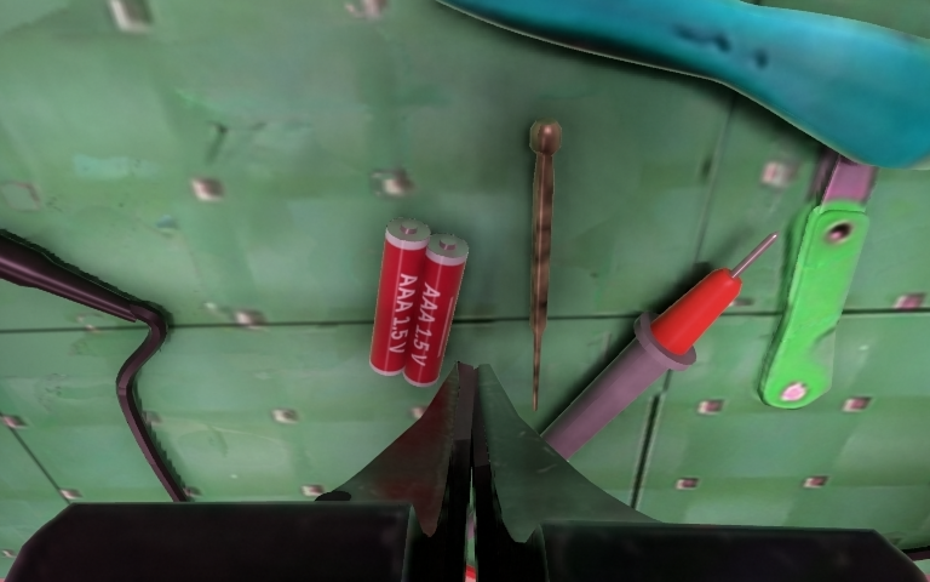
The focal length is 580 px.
Prompt: What is the distance that the fingertips are from the black multimeter probe at (57, 281), in cm?
Response: 10.0

Prompt: Which side of the fingers is the small screwdriver at (540, 137) on, and how far over, in cm? Positive means right.
Response: 1.3

Prompt: whats the distance to the grey multimeter probe at (705, 301) from the gripper fingers
Give it in cm.
Response: 5.6

Prompt: need to line the fingers up with the spot at pixel (790, 113), which way, left or right?
Response: right

Prompt: Are the gripper and the green folding knife at (791, 370) aligned to within 4.8 centimeters?
Response: no

Prompt: Which of the spot at pixel (592, 10) and the red battery at (432, 334) is closer to the fingertips of the robot arm?
Response: red battery at (432, 334)

Prompt: Tell me how much farther the gripper must advance to line up with the small screwdriver at (540, 137). Give it in cm.
Response: 1.9

Prompt: Relative to the TCP, is the spot at pixel (807, 401) off to the right?
Response: yes

